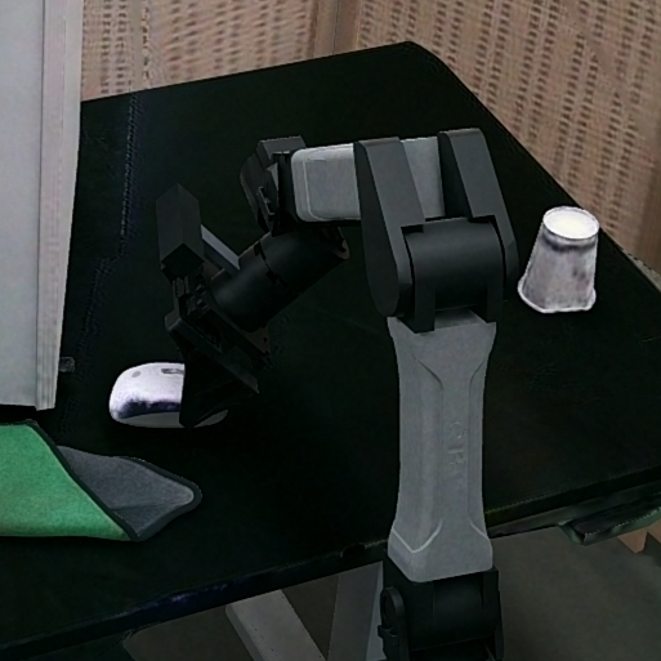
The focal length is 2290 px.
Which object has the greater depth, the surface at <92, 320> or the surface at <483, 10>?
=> surface at <483, 10>
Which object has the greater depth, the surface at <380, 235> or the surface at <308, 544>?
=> surface at <308, 544>
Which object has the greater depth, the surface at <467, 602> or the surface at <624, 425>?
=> surface at <624, 425>
